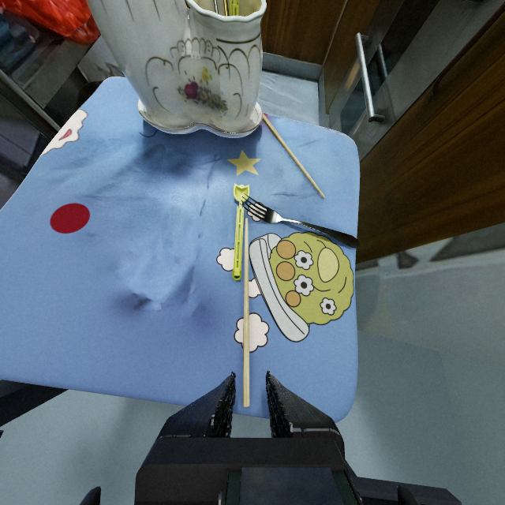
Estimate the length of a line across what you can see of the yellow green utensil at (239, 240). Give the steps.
Real size ≈ 14.1 cm
Edge pixels: (239, 280), (241, 184)
Apparent size = √((241 - 239)² + (280 - 184)²) = 96 px
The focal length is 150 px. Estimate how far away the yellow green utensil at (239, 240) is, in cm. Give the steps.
Depth = focal length × real size / apparent size = 150 × 14.1 / 96 = 22.0 cm
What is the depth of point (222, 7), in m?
0.18
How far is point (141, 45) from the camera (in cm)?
15.4
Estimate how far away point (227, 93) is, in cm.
19.8
